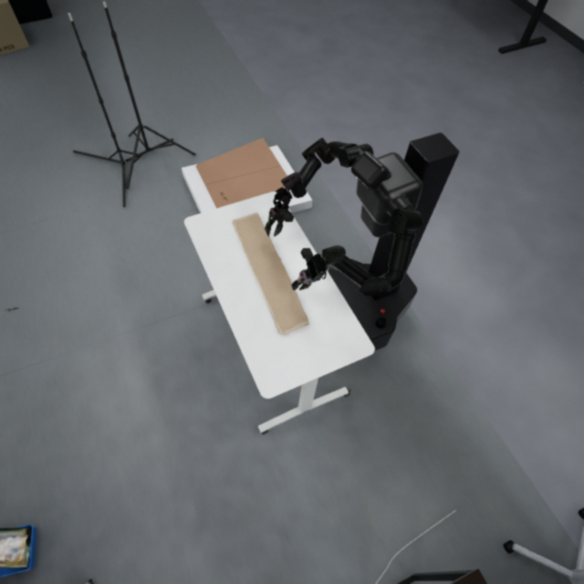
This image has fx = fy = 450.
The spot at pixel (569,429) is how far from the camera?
2.84 m
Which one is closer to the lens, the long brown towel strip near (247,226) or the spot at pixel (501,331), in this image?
the long brown towel strip near (247,226)
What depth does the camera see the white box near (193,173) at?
3.81 m
